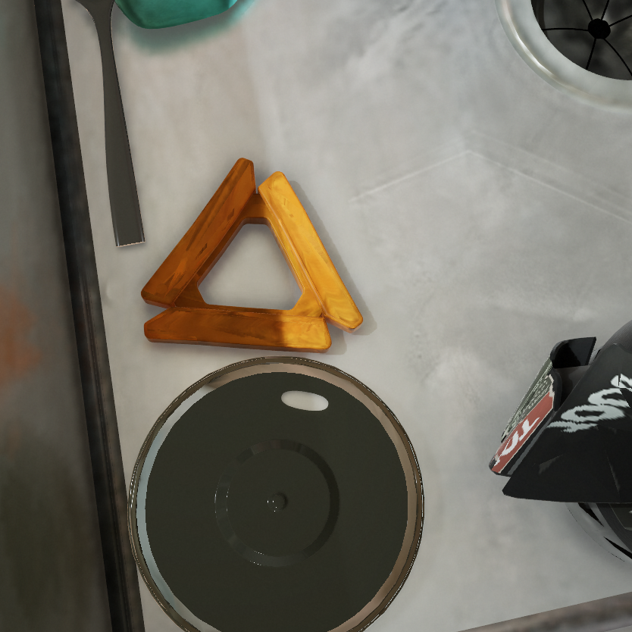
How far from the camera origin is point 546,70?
1.202 ft

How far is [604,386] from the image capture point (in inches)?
8.04

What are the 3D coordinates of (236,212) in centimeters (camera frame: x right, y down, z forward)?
(-3.3, -4.3, 32.9)

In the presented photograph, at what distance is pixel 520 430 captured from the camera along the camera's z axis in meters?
0.246

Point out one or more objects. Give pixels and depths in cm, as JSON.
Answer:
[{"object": "dark lid", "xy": [315, 499], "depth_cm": 31.0}, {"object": "dark gray fork", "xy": [122, 173], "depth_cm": 33.5}, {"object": "orange triangular stand", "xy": [301, 237], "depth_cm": 32.8}]

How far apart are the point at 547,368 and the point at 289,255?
122 millimetres

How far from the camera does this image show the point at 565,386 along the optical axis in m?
0.255

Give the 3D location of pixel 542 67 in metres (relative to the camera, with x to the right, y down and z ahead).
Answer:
(0.106, -0.116, 0.367)

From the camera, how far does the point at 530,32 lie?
0.371m

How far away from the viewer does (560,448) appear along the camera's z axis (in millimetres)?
213

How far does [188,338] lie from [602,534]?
173 millimetres

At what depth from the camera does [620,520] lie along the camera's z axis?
0.844 ft

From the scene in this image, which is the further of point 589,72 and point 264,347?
point 589,72

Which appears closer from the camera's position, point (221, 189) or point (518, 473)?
point (518, 473)

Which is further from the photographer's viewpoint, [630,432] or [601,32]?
[601,32]

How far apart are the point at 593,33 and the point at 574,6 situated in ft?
0.182

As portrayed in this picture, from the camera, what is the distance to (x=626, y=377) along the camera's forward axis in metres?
0.200

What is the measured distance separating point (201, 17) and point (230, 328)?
144mm
